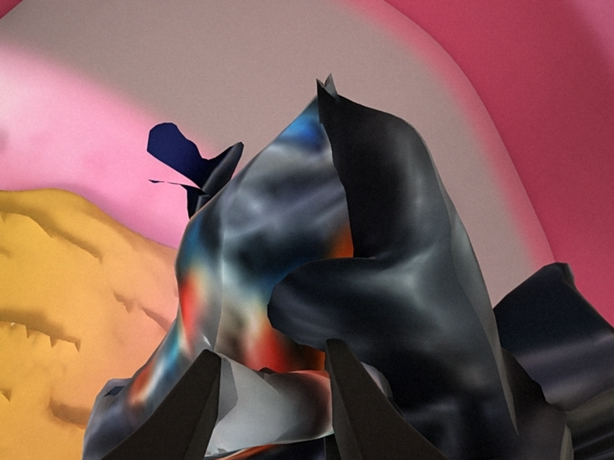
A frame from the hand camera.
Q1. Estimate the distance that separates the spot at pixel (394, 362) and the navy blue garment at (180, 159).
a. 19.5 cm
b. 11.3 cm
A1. a

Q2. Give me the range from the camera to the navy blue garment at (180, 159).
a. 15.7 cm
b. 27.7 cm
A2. b

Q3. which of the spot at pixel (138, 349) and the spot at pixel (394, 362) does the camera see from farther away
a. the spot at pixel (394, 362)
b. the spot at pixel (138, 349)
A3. b

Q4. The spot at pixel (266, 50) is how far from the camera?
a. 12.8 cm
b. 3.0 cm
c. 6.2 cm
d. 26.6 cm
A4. d

